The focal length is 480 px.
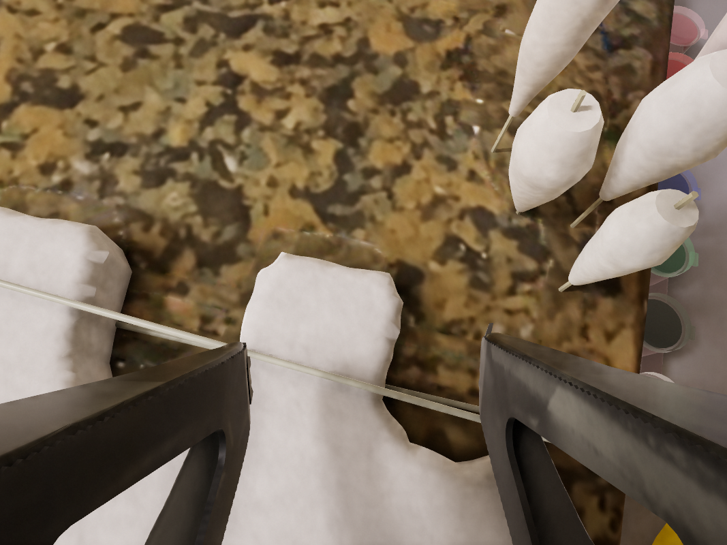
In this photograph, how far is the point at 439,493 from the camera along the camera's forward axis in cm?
10.9

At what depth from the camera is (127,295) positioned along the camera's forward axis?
0.466 ft

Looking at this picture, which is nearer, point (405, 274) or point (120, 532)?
point (120, 532)

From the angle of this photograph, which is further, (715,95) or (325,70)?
(325,70)

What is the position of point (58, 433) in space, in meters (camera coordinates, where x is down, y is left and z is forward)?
(0.013, 0.024, 0.037)

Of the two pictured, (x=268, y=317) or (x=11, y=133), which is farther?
(x=11, y=133)

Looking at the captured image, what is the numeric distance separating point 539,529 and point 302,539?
0.057 m

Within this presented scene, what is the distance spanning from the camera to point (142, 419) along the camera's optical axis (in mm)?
49

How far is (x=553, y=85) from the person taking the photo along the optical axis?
0.179 metres

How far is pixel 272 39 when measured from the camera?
0.180m

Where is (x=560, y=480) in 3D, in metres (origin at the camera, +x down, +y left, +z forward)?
(0.032, -0.030, 0.073)

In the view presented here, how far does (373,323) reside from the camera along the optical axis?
122mm

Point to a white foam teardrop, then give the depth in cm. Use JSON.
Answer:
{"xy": [661, 222], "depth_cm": 9.8}

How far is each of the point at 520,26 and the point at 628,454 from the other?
0.191 m

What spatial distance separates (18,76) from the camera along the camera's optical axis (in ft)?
0.552

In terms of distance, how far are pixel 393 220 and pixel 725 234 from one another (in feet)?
0.555

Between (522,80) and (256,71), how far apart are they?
0.096 metres

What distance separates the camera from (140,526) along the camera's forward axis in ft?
0.341
